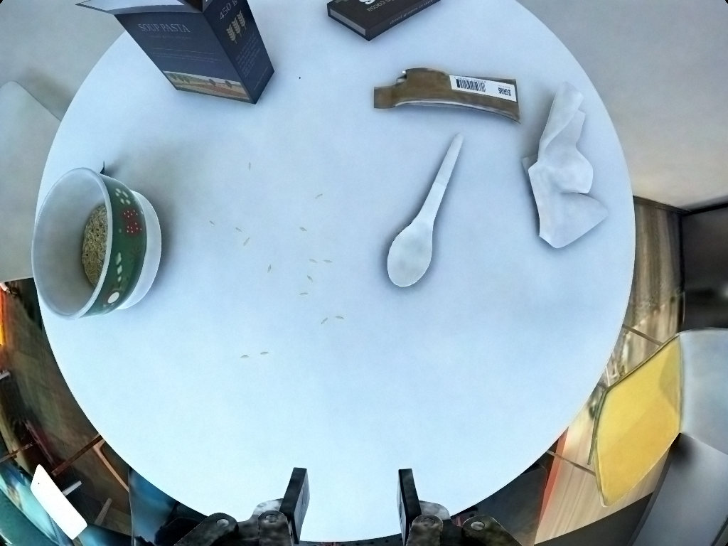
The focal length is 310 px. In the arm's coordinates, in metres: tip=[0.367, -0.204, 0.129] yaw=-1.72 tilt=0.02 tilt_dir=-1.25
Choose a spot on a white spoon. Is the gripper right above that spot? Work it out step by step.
White spoon: at (403, 269)
Spot straight below the gripper: (355, 403)
Error right in the image ≈ 0.039 m
Error up in the image ≈ 0.114 m
Image right, in the arm's axes = (cos(yaw), sin(yaw)) = (cos(-1.72), sin(-1.72)) = (-0.149, -0.989)
Image up, in the arm's axes = (-sin(yaw), cos(yaw)) = (0.989, -0.149)
Move = error right × image right + error up × image up = 0.039 × (-0.149, -0.989) + 0.114 × (0.989, -0.149) = (0.107, -0.056) m
Goal = tip + move = (0.367, -0.204) + (0.107, -0.056) = (0.474, -0.260) m
Distance to move = √(0.107² + (-0.056)²) = 0.121 m
Lined up (within 0.02 m)? 0.121 ≥ 0.02, so no
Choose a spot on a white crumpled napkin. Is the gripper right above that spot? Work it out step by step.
White crumpled napkin: at (559, 175)
Spot straight below the gripper: (355, 403)
Error right in the image ≈ 0.190 m
Error up in the image ≈ 0.201 m
Image right, in the arm's axes = (cos(yaw), sin(yaw)) = (cos(-1.72), sin(-1.72)) = (-0.149, -0.989)
Image up, in the arm's axes = (-sin(yaw), cos(yaw)) = (0.989, -0.149)
Move = error right × image right + error up × image up = 0.190 × (-0.149, -0.989) + 0.201 × (0.989, -0.149) = (0.170, -0.218) m
Goal = tip + move = (0.367, -0.204) + (0.170, -0.218) = (0.537, -0.422) m
Distance to move = √(0.170² + (-0.218)²) = 0.276 m
Lined up (within 0.02 m)? 0.276 ≥ 0.02, so no
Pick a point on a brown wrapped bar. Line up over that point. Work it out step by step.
Brown wrapped bar: at (504, 96)
Spot straight below the gripper: (355, 403)
Error right in the image ≈ 0.140 m
Error up in the image ≈ 0.277 m
Image right, in the arm's axes = (cos(yaw), sin(yaw)) = (cos(-1.72), sin(-1.72)) = (-0.149, -0.989)
Image up, in the arm's axes = (-sin(yaw), cos(yaw)) = (0.989, -0.149)
Move = error right × image right + error up × image up = 0.140 × (-0.149, -0.989) + 0.277 × (0.989, -0.149) = (0.253, -0.180) m
Goal = tip + move = (0.367, -0.204) + (0.253, -0.180) = (0.620, -0.384) m
Distance to move = √(0.253² + (-0.180)²) = 0.310 m
Lined up to begin with (within 0.02 m)? 0.310 ≥ 0.02, so no
